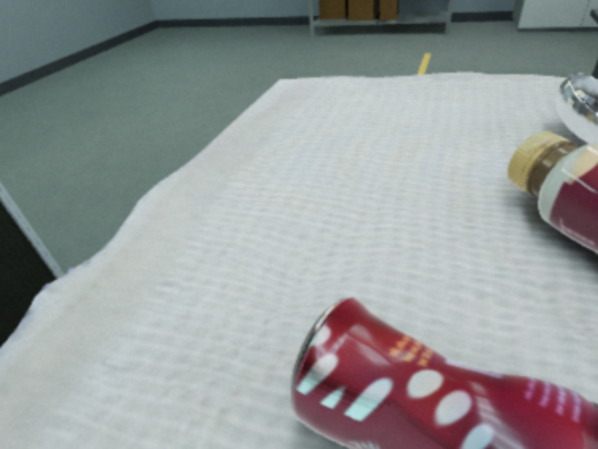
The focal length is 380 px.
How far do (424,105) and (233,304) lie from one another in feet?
0.98

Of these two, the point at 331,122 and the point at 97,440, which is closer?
the point at 97,440

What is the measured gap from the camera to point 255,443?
0.508 feet

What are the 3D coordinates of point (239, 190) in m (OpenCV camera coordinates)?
(-0.046, -0.027, 0.304)

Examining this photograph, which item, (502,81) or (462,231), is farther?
(502,81)

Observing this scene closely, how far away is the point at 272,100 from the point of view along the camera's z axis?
0.45 metres

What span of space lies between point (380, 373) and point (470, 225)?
15.5 centimetres

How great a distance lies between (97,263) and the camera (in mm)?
253

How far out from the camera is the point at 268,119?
1.334 feet

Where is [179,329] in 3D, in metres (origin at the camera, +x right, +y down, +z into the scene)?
(-0.062, 0.055, 0.204)

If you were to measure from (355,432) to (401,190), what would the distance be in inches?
7.57

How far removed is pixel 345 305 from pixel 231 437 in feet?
0.24

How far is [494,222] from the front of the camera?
0.795 feet

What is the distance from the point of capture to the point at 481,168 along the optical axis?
0.29 m

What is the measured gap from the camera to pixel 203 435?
16.0 cm

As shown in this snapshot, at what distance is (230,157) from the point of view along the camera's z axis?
1.144 ft
